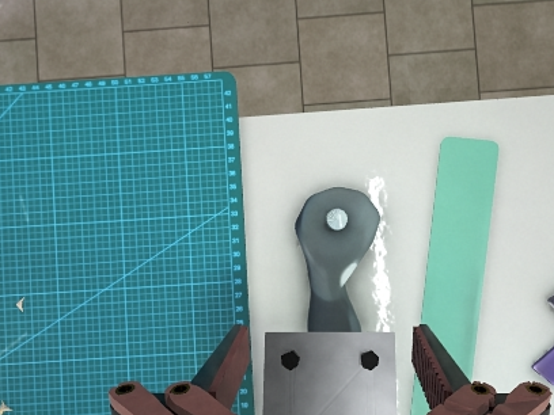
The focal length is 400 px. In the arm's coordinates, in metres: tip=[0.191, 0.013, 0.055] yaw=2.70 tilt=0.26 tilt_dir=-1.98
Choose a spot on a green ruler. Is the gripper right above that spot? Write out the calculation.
Green ruler: at (466, 179)
Where the gripper would land: (331, 314)
Offset right in the image ≈ 0.100 m
Offset up in the image ≈ 0.099 m
Image right, in the arm's axes = (cos(yaw), sin(yaw)) = (cos(2.70), sin(2.70)) = (-0.904, 0.427)
Image up, in the arm's axes = (-sin(yaw), cos(yaw)) = (-0.427, -0.904)
Move = offset right × image right + offset up × image up = 0.100 × (-0.904, 0.427) + 0.099 × (-0.427, -0.904) = (-0.133, -0.047) m
Target = tip + move = (0.191, 0.013) + (-0.133, -0.047) = (0.058, -0.034) m
Distance to move = √((-0.133)² + (-0.047)²) = 0.141 m
Lined up (within 0.02 m)? 0.141 ≥ 0.02, so no
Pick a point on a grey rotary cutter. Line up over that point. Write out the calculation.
Grey rotary cutter: at (351, 214)
Where the gripper would land: (331, 314)
Offset right in the image ≈ 0.013 m
Offset up in the image ≈ 0.070 m
Image right, in the arm's axes = (cos(yaw), sin(yaw)) = (cos(2.70), sin(2.70)) = (-0.904, 0.427)
Image up, in the arm's axes = (-sin(yaw), cos(yaw)) = (-0.427, -0.904)
Move = offset right × image right + offset up × image up = 0.013 × (-0.904, 0.427) + 0.070 × (-0.427, -0.904) = (-0.042, -0.058) m
Target = tip + move = (0.191, 0.013) + (-0.042, -0.058) = (0.149, -0.045) m
Distance to move = √((-0.042)² + (-0.058)²) = 0.072 m
Already lined up (within 0.02 m)? 0.072 ≥ 0.02, so no
